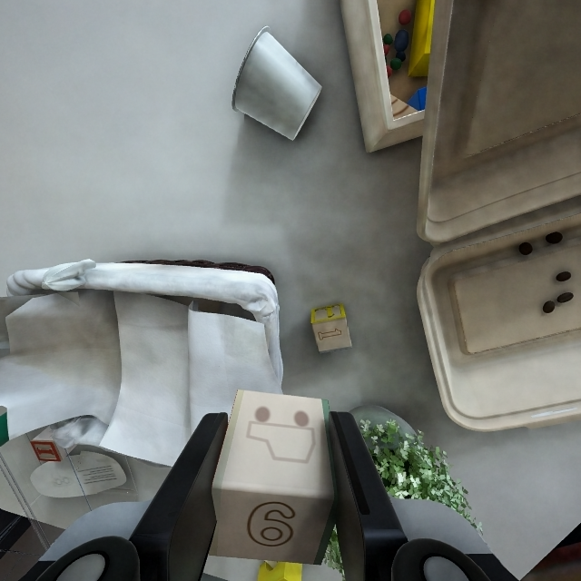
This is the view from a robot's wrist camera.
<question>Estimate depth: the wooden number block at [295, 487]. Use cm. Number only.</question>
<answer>6.0</answer>
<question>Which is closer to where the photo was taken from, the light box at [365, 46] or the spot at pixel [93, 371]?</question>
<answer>light box at [365, 46]</answer>
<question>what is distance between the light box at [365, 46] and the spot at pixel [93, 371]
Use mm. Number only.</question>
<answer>284</answer>
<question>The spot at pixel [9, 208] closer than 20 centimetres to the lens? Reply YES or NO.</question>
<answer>NO</answer>
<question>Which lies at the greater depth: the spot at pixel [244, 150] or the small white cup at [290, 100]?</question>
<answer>spot at pixel [244, 150]</answer>
